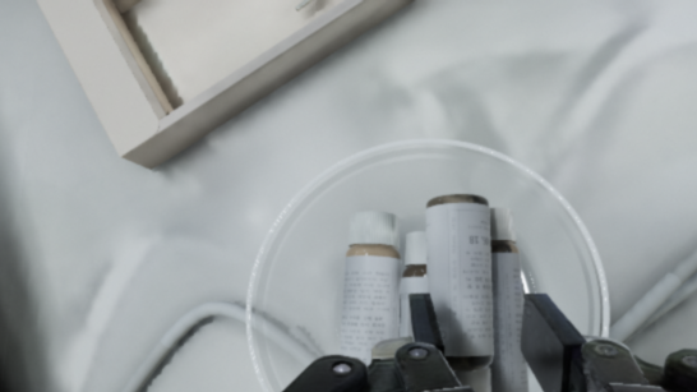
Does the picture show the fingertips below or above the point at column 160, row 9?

Below.

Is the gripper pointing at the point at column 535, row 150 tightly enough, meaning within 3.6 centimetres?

No.

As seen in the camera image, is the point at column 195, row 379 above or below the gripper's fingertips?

Below.

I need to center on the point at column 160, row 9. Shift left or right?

Left.

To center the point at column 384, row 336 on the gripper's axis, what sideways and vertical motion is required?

3.0 centimetres to the left / 2.0 centimetres down.

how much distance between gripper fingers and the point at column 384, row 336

Roughly 4.4 centimetres.

